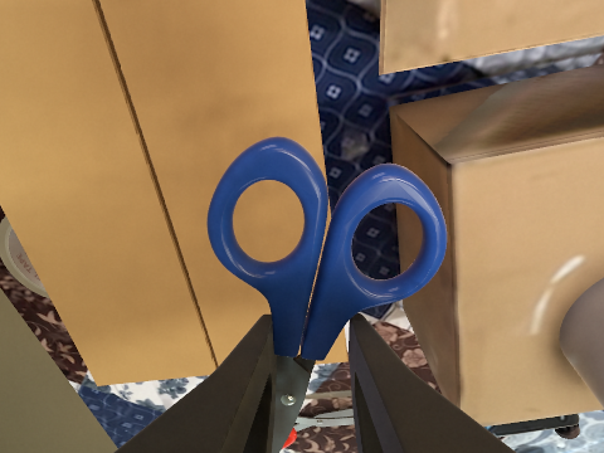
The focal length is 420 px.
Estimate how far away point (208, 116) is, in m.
0.175
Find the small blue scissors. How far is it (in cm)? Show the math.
Pixel: (298, 272)
Edges: (211, 197), (349, 318)
Size in the image = √((349 - 211)² + (318 - 197)²) = 184 px
True size ≈ 4.4 cm
Distance from the camera = focal length × true size / size in the image = 420 × 4.4 / 184 = 10.0 cm
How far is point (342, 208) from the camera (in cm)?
8.9
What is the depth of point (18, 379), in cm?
153.8
